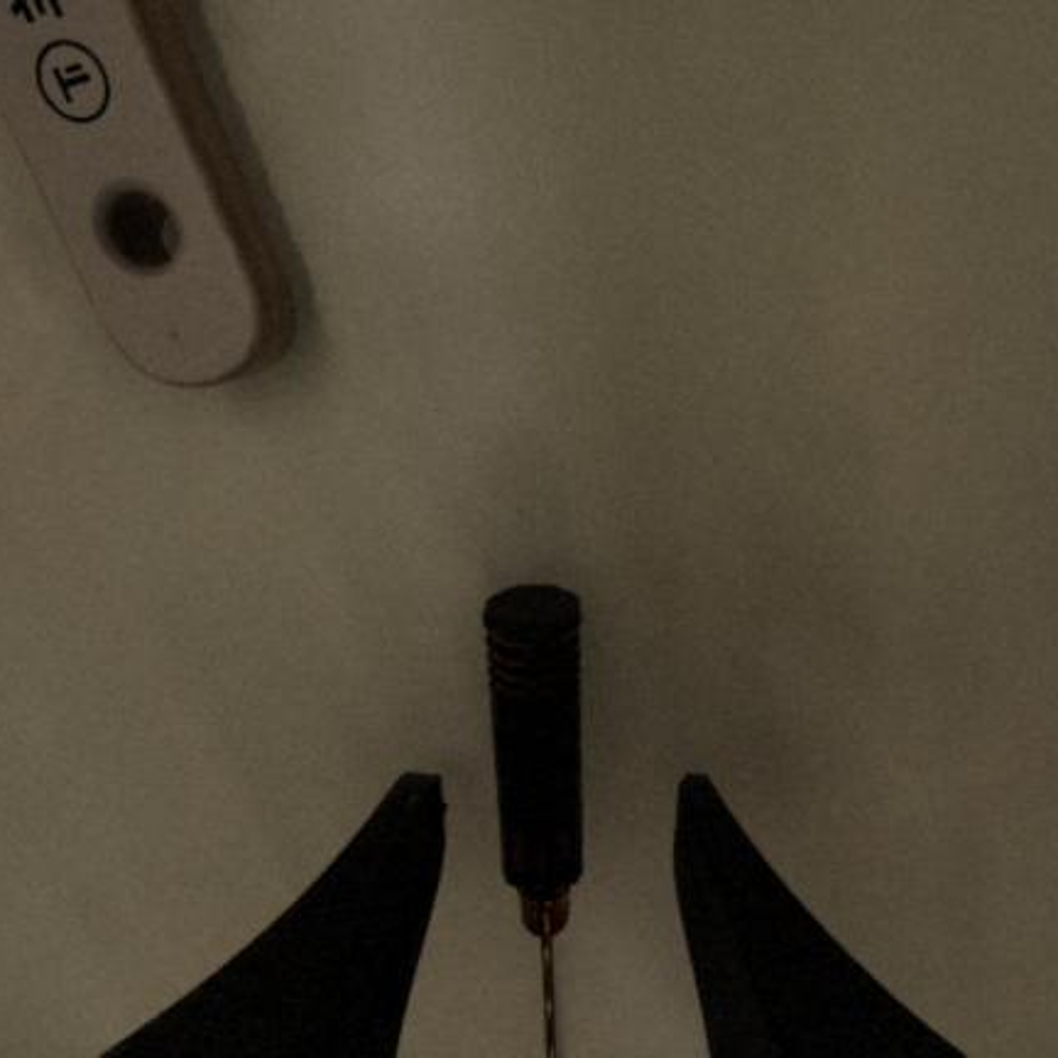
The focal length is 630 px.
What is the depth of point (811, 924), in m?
0.089
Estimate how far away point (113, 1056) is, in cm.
6.7
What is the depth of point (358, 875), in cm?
9.9
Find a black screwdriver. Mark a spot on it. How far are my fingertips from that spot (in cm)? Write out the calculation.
Where the fingertips would meet: pixel (555, 810), depth ≈ 13.1 cm
Black screwdriver: pixel (544, 826), depth ≈ 12.7 cm
Ahead = object depth - fingertip depth = 12.7 - 13.1 = -0.4 cm
Right of the fingertips ≈ -0.2 cm
Down from the fingertips ≈ 0.2 cm
Distance = √(ahead² + right² + down²) = √((-0.4)² + (-0.2)² + 0.2²) = 0.5 cm
